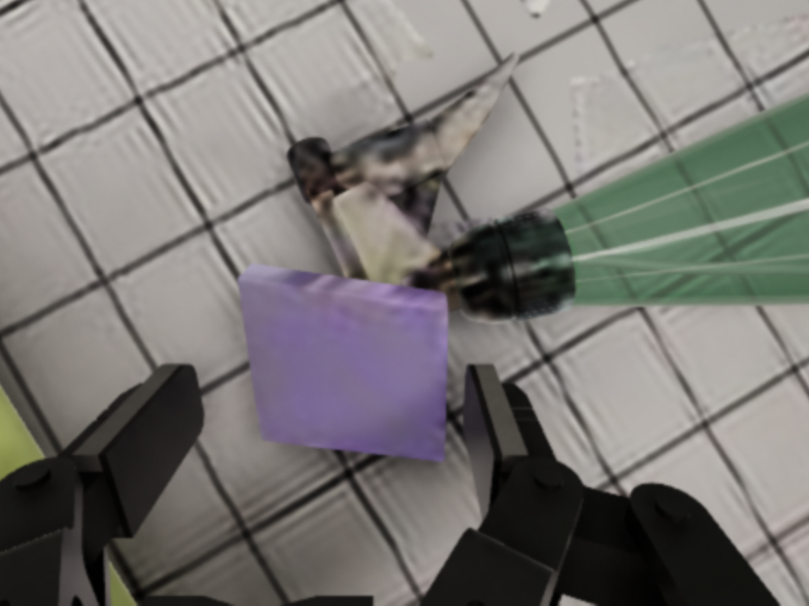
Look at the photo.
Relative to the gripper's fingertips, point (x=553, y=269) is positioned 6.0cm right, 3.3cm up and 0.8cm forward.
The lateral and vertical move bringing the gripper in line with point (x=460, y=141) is 3.8cm right and 6.4cm up.
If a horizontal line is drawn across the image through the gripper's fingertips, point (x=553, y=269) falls above it.
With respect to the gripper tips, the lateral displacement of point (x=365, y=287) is 0.9cm right.
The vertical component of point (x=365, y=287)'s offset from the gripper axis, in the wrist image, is 2.8cm up.
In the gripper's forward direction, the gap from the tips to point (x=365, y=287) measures 0.6cm.
